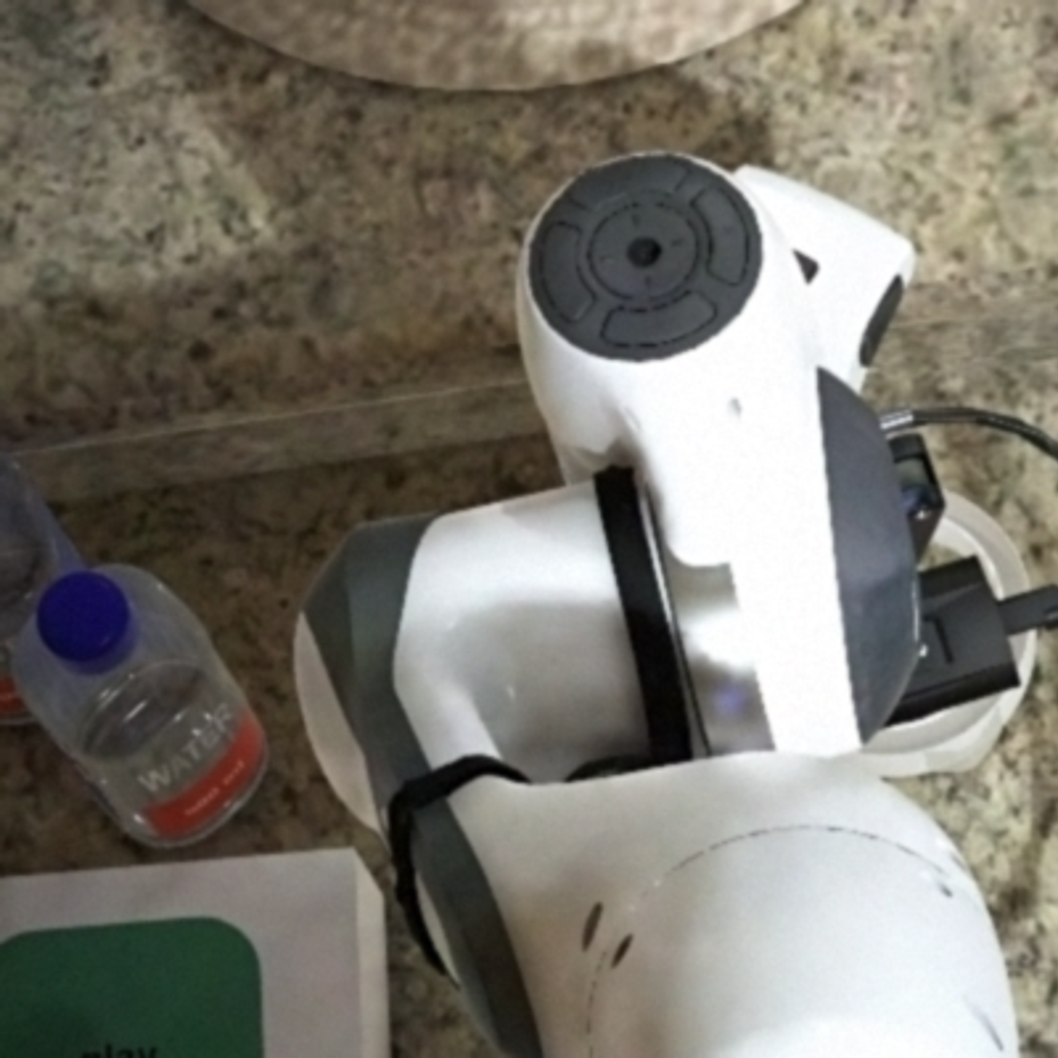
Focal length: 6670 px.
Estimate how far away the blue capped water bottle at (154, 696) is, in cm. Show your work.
Physical span ~ 6.5 cm
Opposite edges: (68, 761), (216, 651)
Apparent span = sqrt((216 - 68)**2 + (761 - 651)**2) = 184 px
Depth = focal length * physical span / apparent span = 6670 * 6.5 / 184 = 235.6 cm
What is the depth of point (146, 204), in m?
2.264
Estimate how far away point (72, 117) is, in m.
2.276
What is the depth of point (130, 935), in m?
2.240
